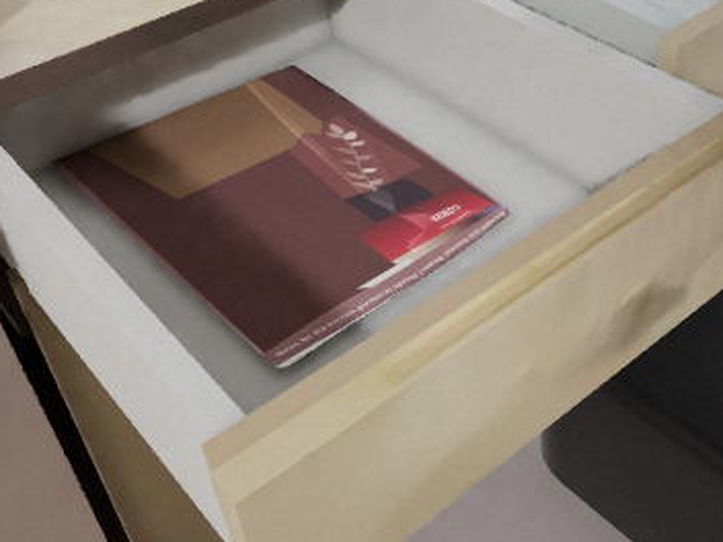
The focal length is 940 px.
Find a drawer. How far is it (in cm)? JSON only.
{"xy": [385, 413], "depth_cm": 42.8}
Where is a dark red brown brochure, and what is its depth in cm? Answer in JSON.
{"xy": [280, 148], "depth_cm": 77.8}
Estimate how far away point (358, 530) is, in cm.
46.0
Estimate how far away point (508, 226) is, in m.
0.698
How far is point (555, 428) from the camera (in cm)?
101.9
